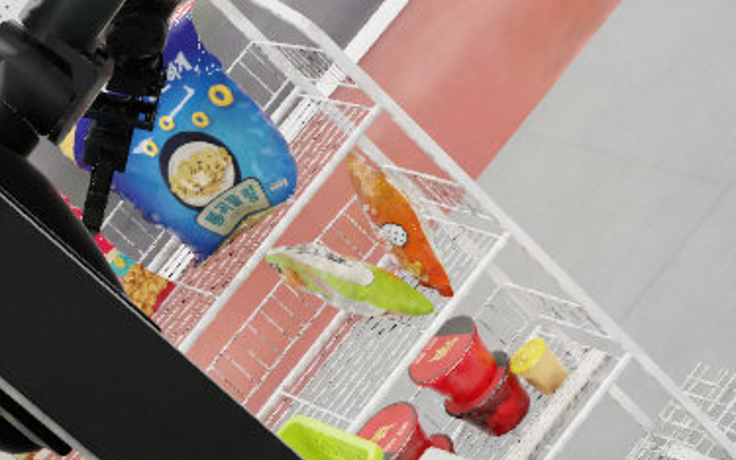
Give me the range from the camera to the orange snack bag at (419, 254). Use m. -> 3.90 m
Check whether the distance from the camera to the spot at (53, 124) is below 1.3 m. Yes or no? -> No
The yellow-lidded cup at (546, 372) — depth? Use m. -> 4.08 m
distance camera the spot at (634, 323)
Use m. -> 4.81 m
